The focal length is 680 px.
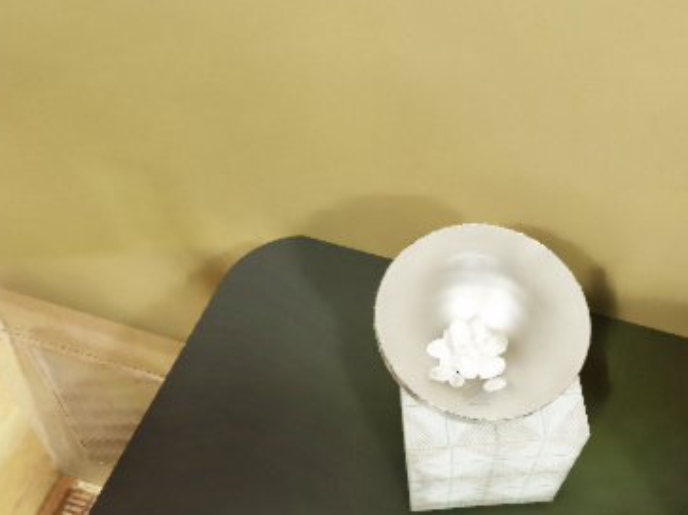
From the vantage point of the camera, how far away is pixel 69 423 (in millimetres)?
1155

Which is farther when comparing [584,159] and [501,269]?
[584,159]

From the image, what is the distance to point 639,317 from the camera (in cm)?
54.5

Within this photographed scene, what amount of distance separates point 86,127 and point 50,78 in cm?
5.0

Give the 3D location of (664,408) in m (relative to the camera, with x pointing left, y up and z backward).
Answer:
(-0.257, -0.121, -0.505)

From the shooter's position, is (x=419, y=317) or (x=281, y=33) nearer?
(x=419, y=317)

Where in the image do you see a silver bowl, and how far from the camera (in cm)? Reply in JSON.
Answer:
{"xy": [493, 264], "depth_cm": 41.9}

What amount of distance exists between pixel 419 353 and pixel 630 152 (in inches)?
7.32

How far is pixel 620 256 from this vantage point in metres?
0.501

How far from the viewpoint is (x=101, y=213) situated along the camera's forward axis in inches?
30.39

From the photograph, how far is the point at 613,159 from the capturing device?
437mm

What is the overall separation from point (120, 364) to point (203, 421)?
1.559ft

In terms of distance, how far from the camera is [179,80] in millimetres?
554

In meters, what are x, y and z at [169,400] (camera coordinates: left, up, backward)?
(0.138, -0.119, -0.562)

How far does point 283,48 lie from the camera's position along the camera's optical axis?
48.5cm

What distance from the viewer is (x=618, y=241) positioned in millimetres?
489

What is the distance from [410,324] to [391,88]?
16.2 centimetres
